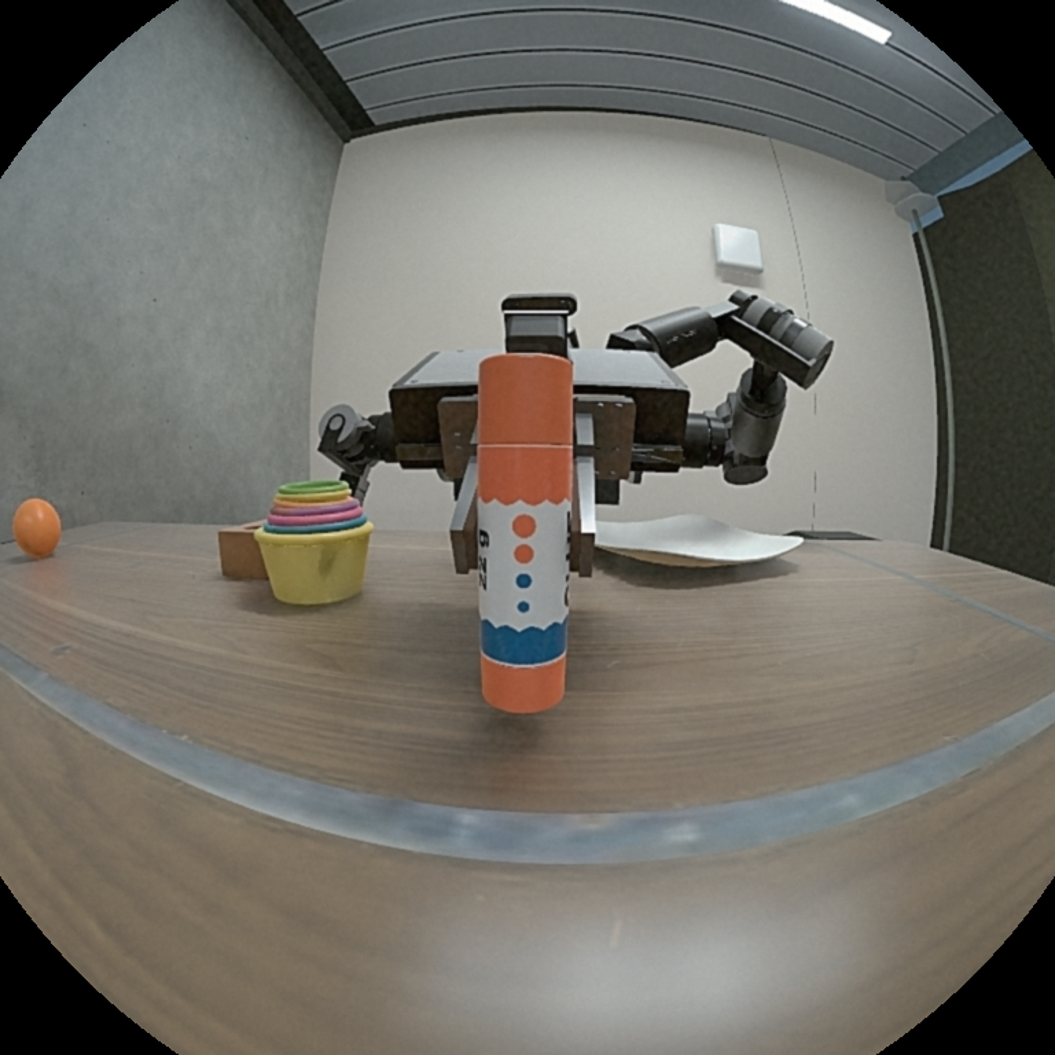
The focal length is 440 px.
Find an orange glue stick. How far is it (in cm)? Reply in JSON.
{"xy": [537, 481], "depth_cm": 11.3}
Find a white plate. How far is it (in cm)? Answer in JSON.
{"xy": [668, 541], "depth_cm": 47.2}
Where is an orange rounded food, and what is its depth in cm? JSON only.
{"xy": [35, 532], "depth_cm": 27.6}
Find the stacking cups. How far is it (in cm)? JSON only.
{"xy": [312, 570], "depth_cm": 24.8}
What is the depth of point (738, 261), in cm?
121.0
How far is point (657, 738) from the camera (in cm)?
13.2
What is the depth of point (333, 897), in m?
0.064
